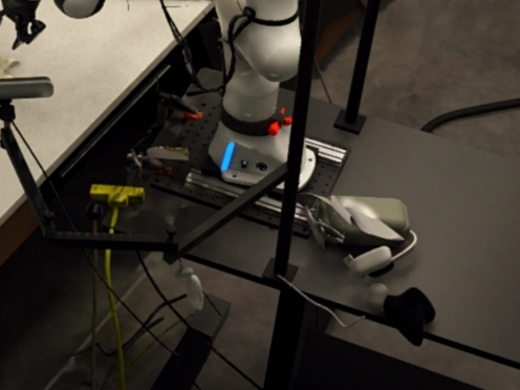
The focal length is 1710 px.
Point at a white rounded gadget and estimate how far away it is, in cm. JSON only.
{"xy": [372, 260], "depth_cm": 331.0}
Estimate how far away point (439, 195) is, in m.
3.623
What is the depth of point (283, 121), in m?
3.533
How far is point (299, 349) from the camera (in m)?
3.902
